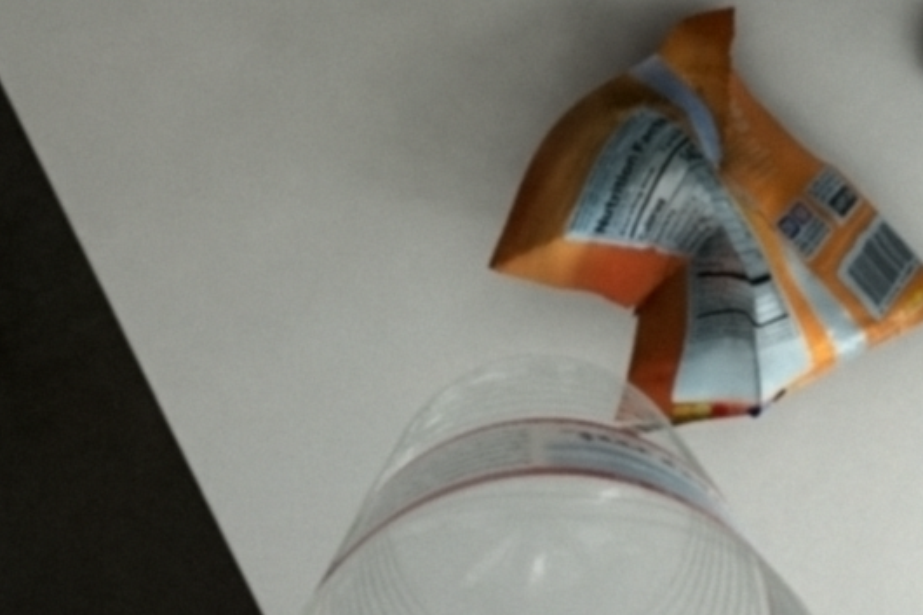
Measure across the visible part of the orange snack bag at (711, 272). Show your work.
Actual span ~ 12.1 cm
Edges: (581, 98), (797, 387)
Span in pixels = sqrt((797 - 581)**2 + (387 - 98)**2) = 361 px
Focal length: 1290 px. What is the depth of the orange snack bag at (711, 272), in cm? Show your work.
Depth = focal length * actual span / span in pixels = 1290 * 12.1 / 361 = 43.2 cm
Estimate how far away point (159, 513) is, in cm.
125.7
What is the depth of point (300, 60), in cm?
46.3
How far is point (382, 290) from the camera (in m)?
0.480
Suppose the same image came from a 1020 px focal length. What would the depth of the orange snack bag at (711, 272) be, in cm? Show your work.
Depth = focal length * actual span / span in pixels = 1020 * 12.1 / 361 = 34.2 cm
